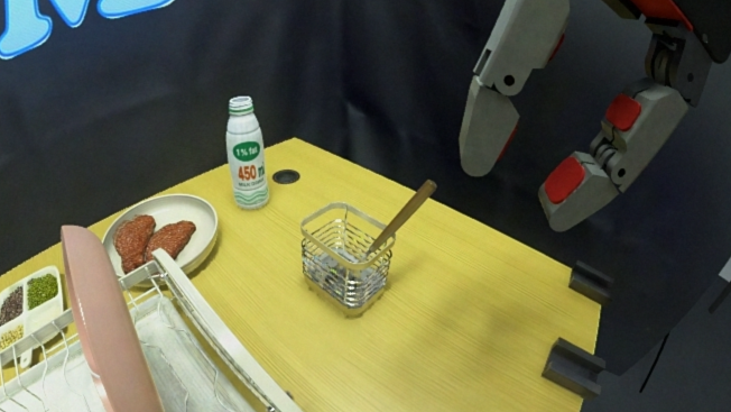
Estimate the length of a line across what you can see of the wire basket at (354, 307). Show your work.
Actual size: about 13.2 cm
Opposite edges: (302, 220), (384, 285)
Size in the image = sqrt((384 - 302)^2 + (285 - 220)^2) = 105 px
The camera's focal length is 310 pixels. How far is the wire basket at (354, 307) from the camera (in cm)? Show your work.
Distance = focal length * actual size / size in the image = 310 * 13.2 / 105 = 39.0 cm
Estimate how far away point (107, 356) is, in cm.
10.7
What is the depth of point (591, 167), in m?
0.146
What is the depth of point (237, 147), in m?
0.476
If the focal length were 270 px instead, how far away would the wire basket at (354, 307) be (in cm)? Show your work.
Distance = focal length * actual size / size in the image = 270 * 13.2 / 105 = 33.9 cm
